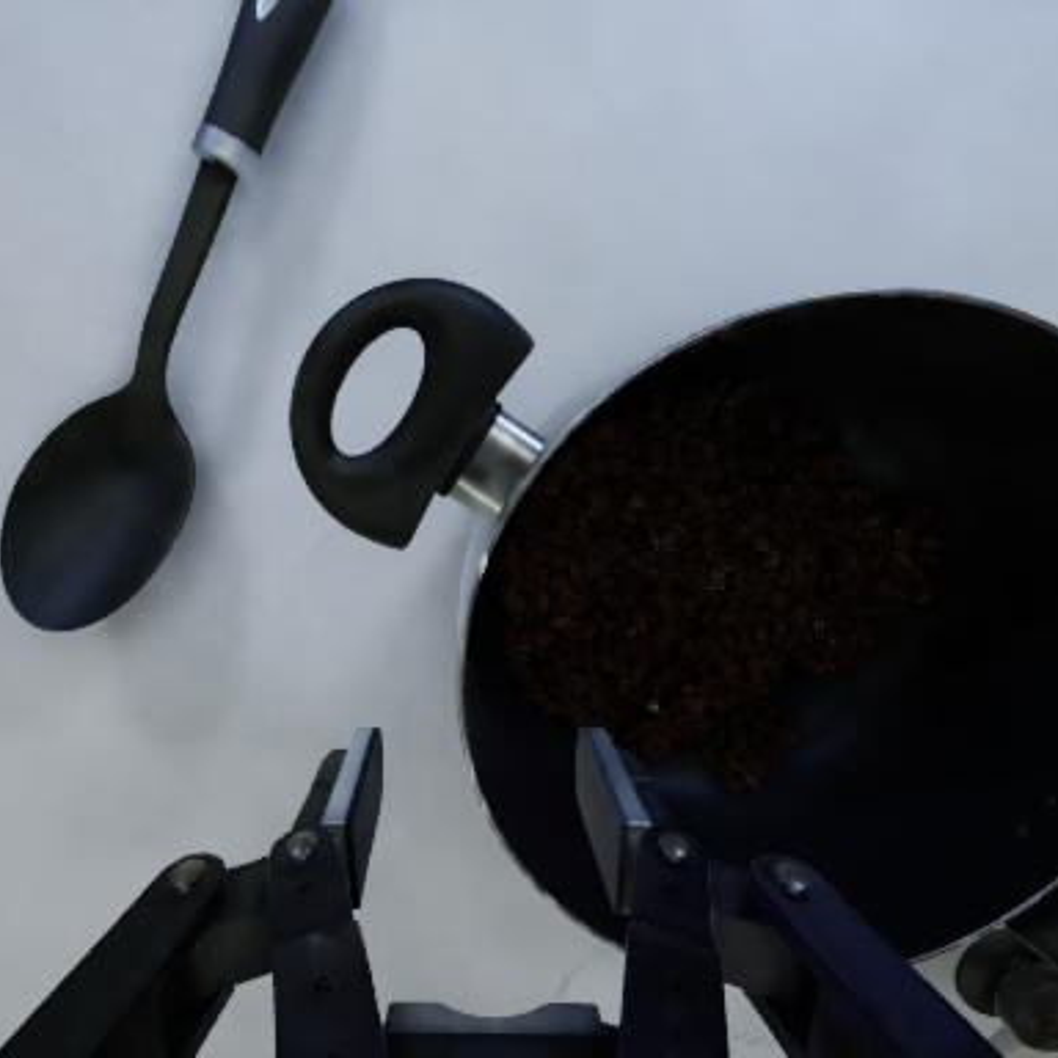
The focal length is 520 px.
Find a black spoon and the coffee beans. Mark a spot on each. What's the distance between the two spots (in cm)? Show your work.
Black spoon: at (128, 505), depth ≈ 25.8 cm
Coffee beans: at (618, 714), depth ≈ 28.1 cm
Gap in the image plane ≈ 27.3 cm
Depth gap = 28.1 − 25.8 = 2.3 cm
Total distance = √(gap in the image plane² + depth gap²) = √(27.3² + 2.3²) = 27.4 cm
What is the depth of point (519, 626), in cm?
27.6
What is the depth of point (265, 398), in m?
0.25
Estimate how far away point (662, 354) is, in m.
0.15
